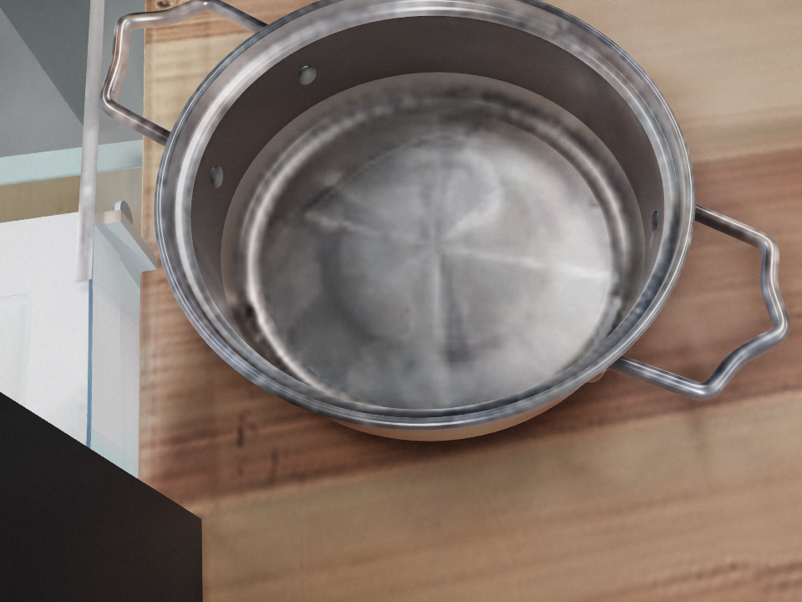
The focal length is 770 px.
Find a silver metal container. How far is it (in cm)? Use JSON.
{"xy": [449, 149], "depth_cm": 18.0}
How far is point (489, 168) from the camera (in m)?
0.178
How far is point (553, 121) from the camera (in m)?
0.183
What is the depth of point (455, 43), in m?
0.174
